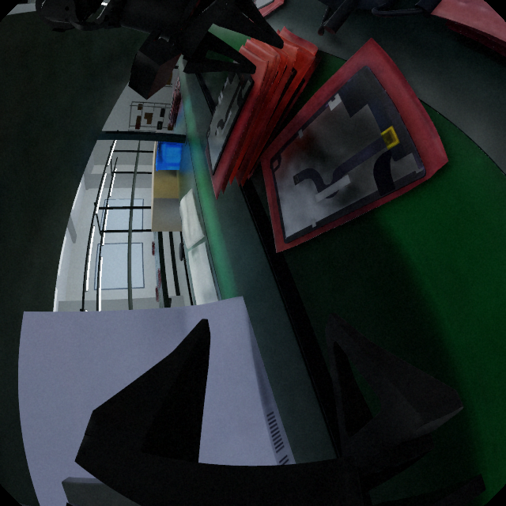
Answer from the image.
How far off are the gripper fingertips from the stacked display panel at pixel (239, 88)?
Around 40 cm to the stacked display panel at pixel (239, 88).
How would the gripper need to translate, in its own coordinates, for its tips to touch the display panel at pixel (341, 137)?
It needs 10 cm right, 9 cm up and 19 cm forward.
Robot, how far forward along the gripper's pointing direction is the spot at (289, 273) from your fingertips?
Roughly 26 cm ahead of the tips.
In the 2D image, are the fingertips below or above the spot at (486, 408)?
In the 2D image, the fingertips are above the spot at (486, 408).
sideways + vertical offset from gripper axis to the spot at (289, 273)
The in-plane displacement from the gripper axis to the spot at (289, 273) amounts to 6 cm right and 15 cm down.
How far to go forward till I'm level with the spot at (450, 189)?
About 7 cm.
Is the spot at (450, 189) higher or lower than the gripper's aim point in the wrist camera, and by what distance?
Estimate: 7 cm up.
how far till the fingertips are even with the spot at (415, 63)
That'd be 13 cm.
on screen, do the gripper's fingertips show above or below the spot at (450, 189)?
The gripper's fingertips appear below the spot at (450, 189) in the camera image.
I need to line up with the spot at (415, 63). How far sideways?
15 cm right.
